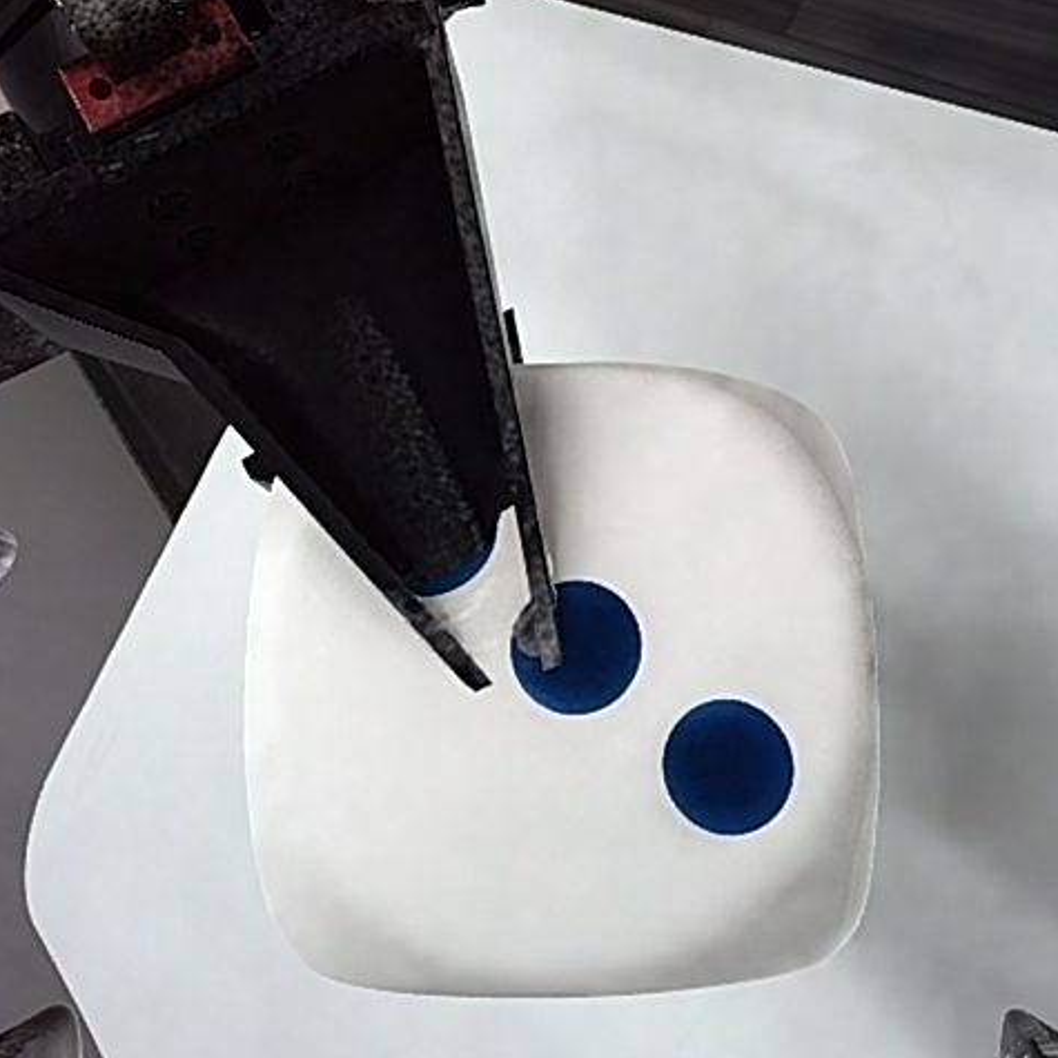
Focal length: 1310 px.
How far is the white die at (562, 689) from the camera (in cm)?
16.3
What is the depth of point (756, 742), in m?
0.164
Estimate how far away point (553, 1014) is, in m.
0.364
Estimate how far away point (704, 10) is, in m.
1.557
